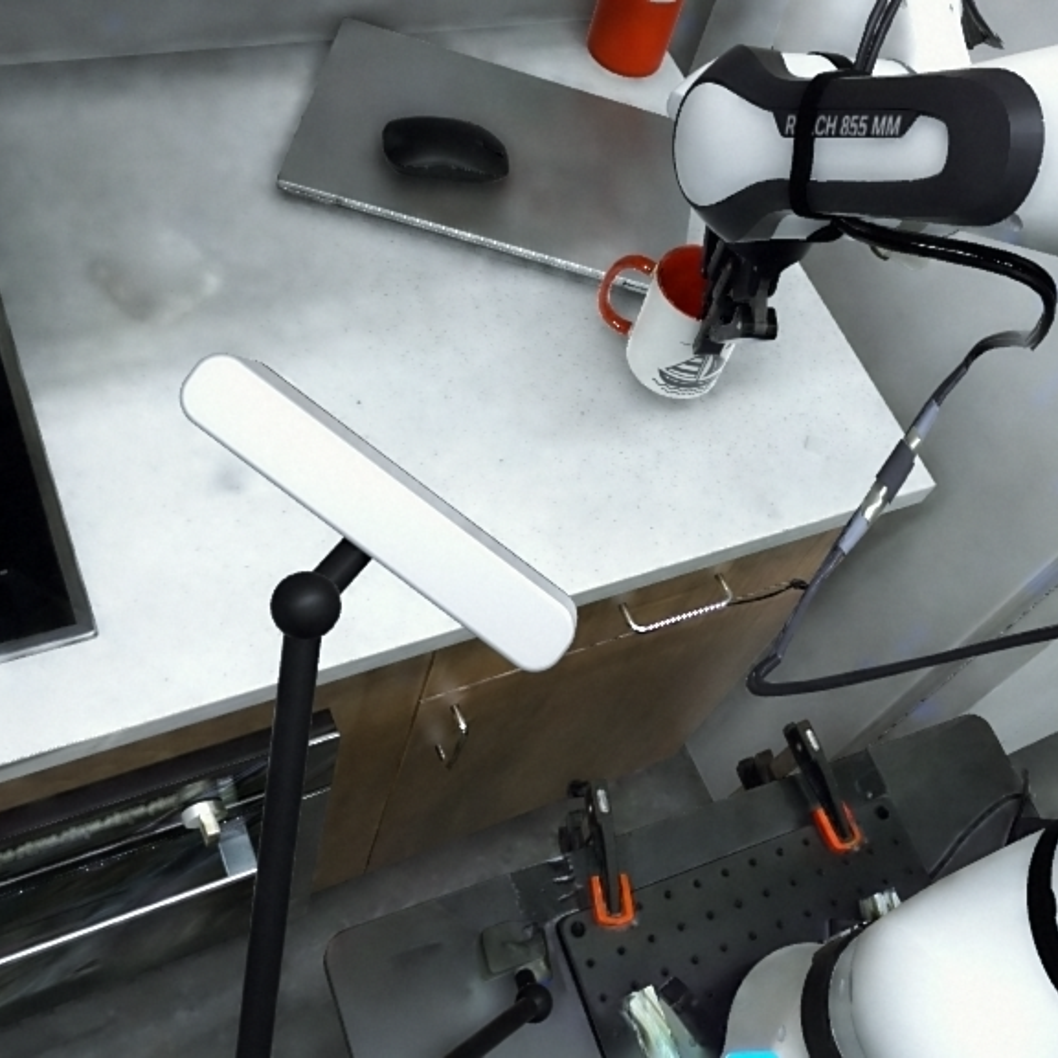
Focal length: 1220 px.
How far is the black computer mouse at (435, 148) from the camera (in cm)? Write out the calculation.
Actual span ≈ 10.9 cm
Opposite edges: (384, 144), (506, 154)
Span in the image = √((506 - 384)² + (154 - 144)²) = 122 px
Depth = focal length × actual span / span in the image = 1220 × 10.9 / 122 = 109.0 cm
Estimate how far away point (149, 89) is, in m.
1.07
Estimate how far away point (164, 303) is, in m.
0.96
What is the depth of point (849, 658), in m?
1.40
